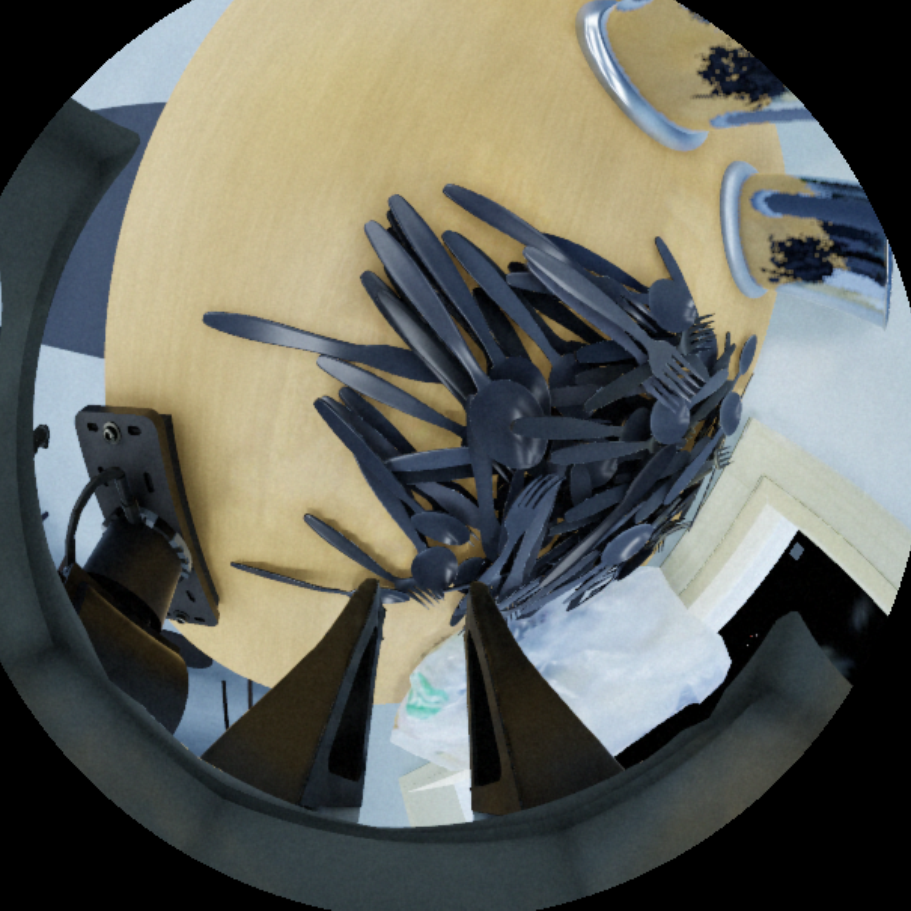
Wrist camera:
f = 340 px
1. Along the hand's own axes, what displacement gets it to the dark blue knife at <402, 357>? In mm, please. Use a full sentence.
I'd say 16 mm to the left, 38 mm up and 122 mm forward.
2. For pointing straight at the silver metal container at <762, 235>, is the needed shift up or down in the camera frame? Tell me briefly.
Up.
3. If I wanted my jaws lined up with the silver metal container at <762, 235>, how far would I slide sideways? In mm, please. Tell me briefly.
Should be 289 mm to the right.
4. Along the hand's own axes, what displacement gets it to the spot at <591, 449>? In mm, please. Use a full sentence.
Shift 98 mm to the right, 11 mm down and 106 mm forward.
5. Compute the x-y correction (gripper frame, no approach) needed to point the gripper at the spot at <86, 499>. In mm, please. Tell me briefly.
About 183 mm to the left and 4 mm up.
